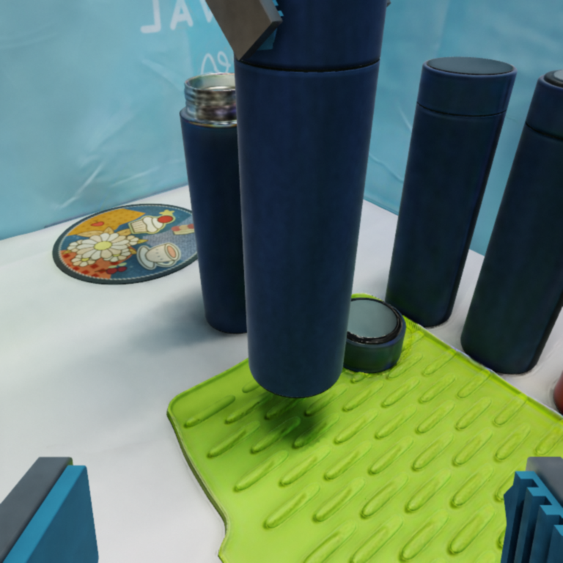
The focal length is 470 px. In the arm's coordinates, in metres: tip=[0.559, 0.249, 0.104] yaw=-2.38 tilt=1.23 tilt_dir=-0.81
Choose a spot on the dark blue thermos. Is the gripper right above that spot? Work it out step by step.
Dark blue thermos: at (306, 116)
Going straight down, the gripper lands: below the picture
Gap right in the picture ≈ 0.007 m
Gap up in the picture ≈ 0.148 m
Picture right, in the arm's axes = (cos(yaw), sin(yaw)) = (cos(-2.38), sin(-2.38)) = (-0.724, -0.690)
Picture up, in the arm's axes = (-sin(yaw), cos(yaw)) = (0.690, -0.724)
Move = gap right × picture right + gap up × picture up = 0.007 × (-0.724, -0.690) + 0.148 × (0.690, -0.724) = (0.097, -0.112) m
New position = tip + move = (0.559, 0.249) + (0.097, -0.112) = (0.656, 0.137) m
Distance to move = √(0.097² + (-0.112)²) = 0.148 m
Lined up (within 0.02 m)? 0.148 ≥ 0.02, so no
